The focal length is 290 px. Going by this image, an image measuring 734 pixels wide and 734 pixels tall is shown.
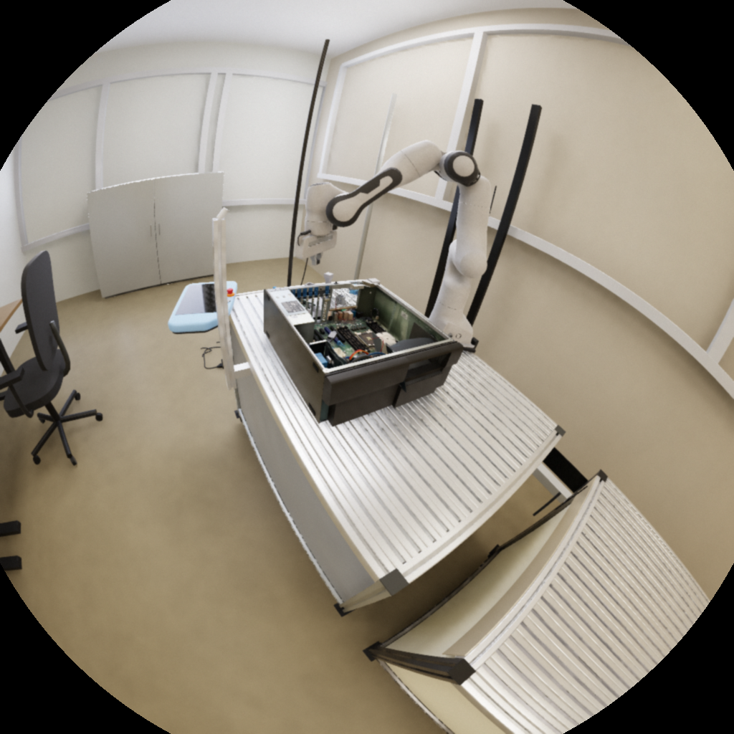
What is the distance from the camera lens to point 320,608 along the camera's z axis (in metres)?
0.90

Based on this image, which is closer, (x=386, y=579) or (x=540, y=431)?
(x=386, y=579)

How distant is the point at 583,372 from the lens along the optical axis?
132.9 cm

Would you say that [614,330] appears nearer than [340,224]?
No

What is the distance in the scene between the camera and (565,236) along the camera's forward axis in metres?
1.22

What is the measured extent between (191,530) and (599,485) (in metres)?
1.66

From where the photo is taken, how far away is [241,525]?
1121mm

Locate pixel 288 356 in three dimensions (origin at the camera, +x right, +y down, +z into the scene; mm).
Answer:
(-211, -28, 752)

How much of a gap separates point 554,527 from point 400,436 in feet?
2.12

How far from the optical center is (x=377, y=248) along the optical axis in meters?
2.58

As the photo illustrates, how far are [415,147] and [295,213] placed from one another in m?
0.73

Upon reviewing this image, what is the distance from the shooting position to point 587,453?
1357mm

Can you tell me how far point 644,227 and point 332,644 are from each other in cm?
237.5

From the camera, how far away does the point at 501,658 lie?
289 millimetres

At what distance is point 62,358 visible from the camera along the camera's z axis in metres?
0.99

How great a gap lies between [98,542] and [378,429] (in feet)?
4.96

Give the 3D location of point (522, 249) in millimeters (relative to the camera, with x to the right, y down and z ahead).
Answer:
(949, -713, 1467)

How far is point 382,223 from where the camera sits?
95.67 inches

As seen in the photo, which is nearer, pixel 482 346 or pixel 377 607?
pixel 377 607

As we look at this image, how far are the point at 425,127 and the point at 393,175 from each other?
171.2 centimetres

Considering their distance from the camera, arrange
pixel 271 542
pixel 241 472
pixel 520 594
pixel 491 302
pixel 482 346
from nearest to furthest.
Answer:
pixel 520 594 → pixel 271 542 → pixel 241 472 → pixel 491 302 → pixel 482 346

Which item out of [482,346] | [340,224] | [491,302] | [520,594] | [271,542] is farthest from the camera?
[482,346]

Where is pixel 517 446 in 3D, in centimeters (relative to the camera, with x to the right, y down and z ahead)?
(44.1, 23.5, 74.1)
